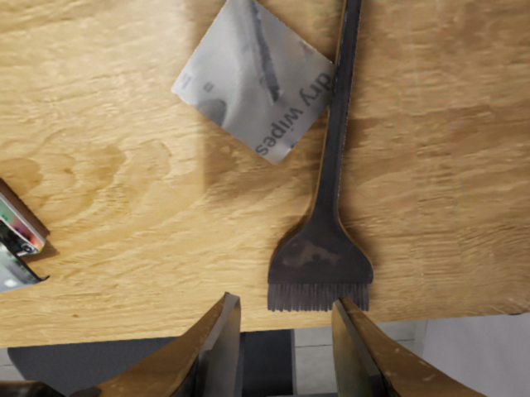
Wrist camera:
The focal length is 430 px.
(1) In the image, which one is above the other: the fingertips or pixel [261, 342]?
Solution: the fingertips
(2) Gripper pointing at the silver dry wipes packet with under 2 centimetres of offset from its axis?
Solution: nope
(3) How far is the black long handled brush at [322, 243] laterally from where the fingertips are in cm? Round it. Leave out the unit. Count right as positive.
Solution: +2
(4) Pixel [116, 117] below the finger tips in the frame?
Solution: nope
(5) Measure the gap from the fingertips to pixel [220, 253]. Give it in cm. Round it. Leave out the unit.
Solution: 9
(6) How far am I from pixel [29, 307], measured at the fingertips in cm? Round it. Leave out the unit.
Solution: 18
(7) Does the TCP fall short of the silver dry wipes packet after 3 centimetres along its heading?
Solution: yep
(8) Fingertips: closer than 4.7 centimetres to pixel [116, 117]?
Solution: nope
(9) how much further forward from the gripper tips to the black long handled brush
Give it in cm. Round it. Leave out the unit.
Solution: 5
